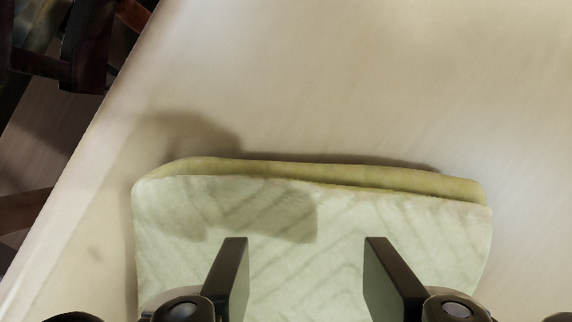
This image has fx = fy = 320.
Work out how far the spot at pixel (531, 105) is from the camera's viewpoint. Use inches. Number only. 6.4
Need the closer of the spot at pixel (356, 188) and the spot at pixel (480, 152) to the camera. spot at pixel (356, 188)
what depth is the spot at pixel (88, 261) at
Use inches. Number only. 6.9
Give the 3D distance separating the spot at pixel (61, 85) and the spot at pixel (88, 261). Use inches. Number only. 6.2
